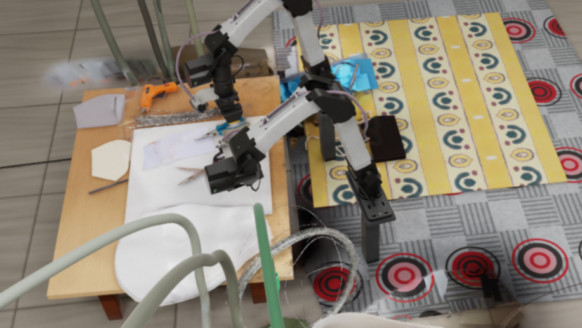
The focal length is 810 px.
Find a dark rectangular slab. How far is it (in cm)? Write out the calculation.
Pixel: (380, 140)
Edge pixels: (368, 143), (399, 134)
Size in the image = sqrt((399 - 368)**2 + (143 - 134)**2) = 32 px
Real size ~ 11.6 cm
Depth = focal length * real size / size in the image = 810 * 11.6 / 32 = 293.6 cm
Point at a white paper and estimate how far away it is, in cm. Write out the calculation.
Pixel: (165, 154)
Edge pixels: (142, 156), (211, 137)
Size in the image = sqrt((211 - 142)**2 + (156 - 137)**2) = 72 px
Real size ~ 20.3 cm
Depth = focal length * real size / size in the image = 810 * 20.3 / 72 = 228.4 cm
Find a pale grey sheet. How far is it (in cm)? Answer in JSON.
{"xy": [89, 117], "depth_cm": 244.7}
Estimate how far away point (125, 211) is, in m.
2.192
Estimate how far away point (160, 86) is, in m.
2.527
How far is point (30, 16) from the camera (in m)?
3.302
